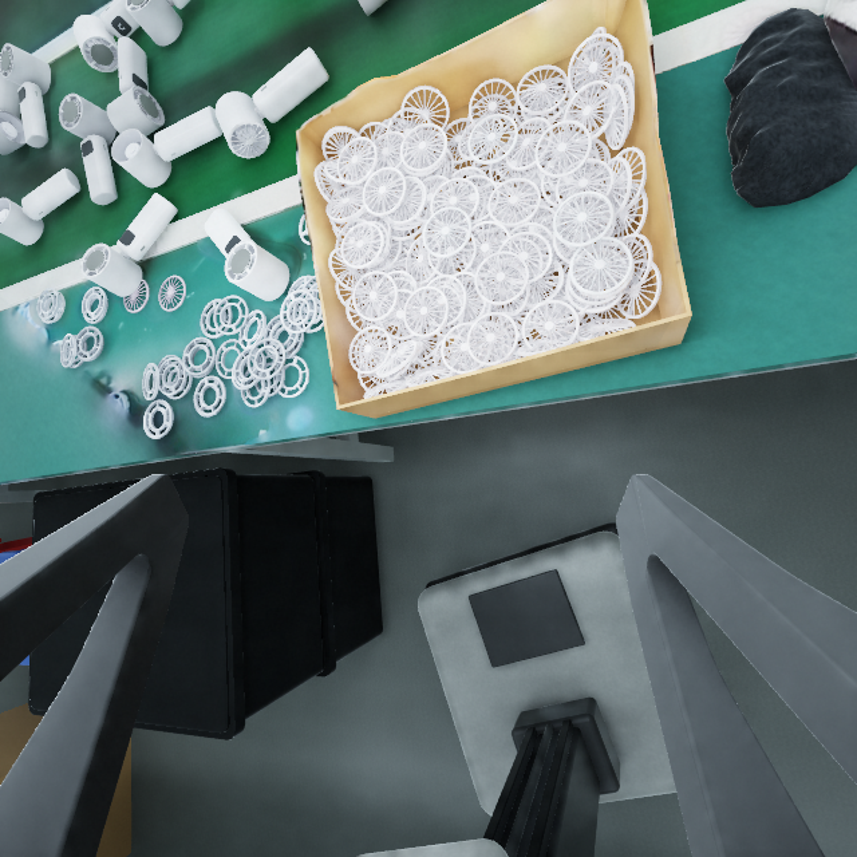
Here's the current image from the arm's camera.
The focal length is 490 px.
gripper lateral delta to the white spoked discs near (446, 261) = 2.4 cm to the right
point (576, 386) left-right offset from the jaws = 14.9 cm to the right
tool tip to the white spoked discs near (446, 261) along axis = 42.3 cm
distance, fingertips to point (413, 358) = 39.7 cm
